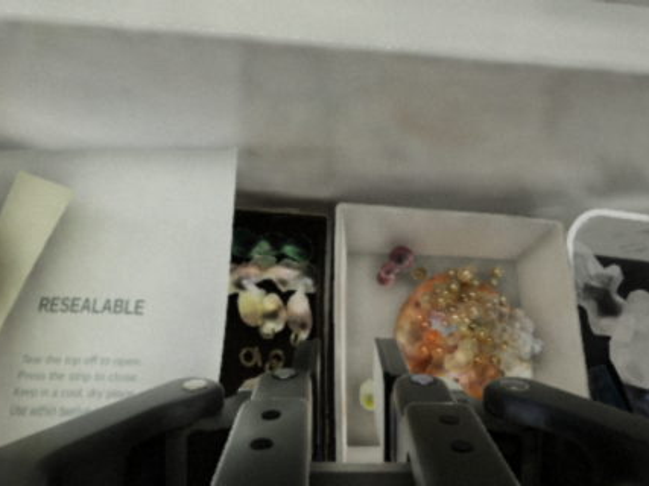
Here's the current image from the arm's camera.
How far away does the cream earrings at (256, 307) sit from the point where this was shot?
The depth is 8.1 inches.
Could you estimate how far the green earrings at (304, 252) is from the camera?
8.7 inches.
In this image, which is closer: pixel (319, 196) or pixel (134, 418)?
That's pixel (134, 418).
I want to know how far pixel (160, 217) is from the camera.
Looks like 6.7 inches.
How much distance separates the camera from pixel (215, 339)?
Close to 6.5 inches.
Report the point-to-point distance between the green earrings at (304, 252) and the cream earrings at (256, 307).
About 1.4 inches apart.
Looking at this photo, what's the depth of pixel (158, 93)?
Its depth is about 5.5 inches.
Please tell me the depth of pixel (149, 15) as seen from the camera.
Its depth is about 4.5 inches.
